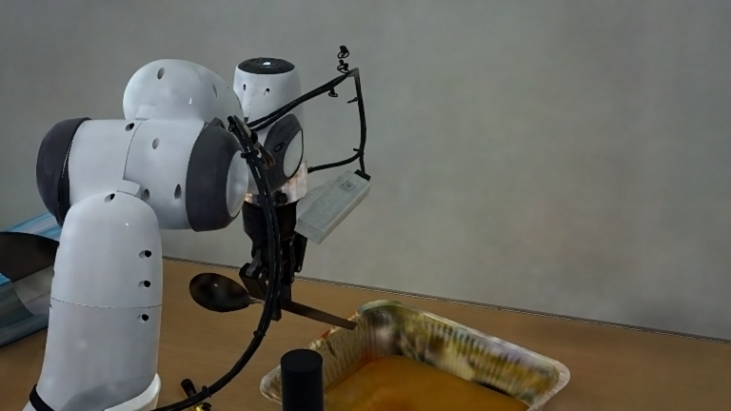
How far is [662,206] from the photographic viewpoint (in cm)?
301.8

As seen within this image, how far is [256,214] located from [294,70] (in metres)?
0.195

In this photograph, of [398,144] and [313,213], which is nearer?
[313,213]

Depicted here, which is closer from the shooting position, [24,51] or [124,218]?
[124,218]

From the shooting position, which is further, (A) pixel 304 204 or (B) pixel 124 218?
(A) pixel 304 204

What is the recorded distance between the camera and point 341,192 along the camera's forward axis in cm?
283.7

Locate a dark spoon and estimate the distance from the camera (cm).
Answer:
(229, 290), 297.3 cm

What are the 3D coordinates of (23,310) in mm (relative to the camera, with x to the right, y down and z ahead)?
(-460, 141, 3085)

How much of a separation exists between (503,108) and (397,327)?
321 mm

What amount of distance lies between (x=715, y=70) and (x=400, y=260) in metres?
0.548

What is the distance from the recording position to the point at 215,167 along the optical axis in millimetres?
2283

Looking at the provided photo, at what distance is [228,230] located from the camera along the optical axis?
128.28 inches

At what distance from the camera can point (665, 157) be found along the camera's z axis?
2981mm

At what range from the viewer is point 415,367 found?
3007 millimetres

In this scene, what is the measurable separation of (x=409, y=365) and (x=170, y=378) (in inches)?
12.36

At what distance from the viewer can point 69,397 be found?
2.234 m

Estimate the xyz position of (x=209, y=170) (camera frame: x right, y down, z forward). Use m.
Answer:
(-0.155, -0.035, 2.281)

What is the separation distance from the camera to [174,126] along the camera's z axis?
2.323 m
